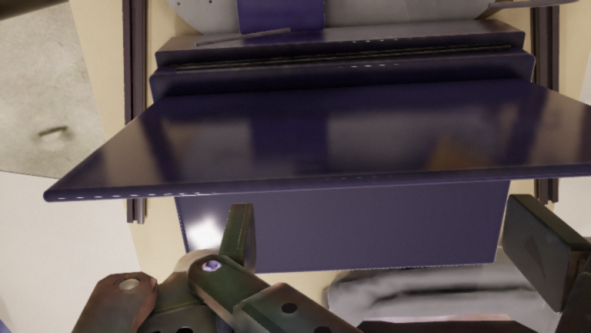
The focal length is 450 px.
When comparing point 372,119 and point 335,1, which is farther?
point 335,1

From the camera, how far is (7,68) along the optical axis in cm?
160.0

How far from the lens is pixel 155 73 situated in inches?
19.46

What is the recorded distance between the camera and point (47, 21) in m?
1.529

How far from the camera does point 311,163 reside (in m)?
0.286

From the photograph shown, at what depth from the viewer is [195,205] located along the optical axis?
565mm

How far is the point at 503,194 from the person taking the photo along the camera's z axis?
1.836ft

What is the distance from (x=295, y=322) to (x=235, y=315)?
0.61 inches

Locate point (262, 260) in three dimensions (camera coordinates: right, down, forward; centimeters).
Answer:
(-4.4, 12.6, 60.8)

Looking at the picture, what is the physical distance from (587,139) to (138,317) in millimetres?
310

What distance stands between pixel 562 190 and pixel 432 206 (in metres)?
1.562

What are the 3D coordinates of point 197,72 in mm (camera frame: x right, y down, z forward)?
(-107, -103, 491)

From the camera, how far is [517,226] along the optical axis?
145 mm

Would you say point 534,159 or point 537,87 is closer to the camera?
point 534,159

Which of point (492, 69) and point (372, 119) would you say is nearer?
point (372, 119)

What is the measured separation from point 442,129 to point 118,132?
0.849 feet

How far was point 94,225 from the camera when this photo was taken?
74.59 inches

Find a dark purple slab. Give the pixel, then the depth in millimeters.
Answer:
[426, 169], 267 millimeters
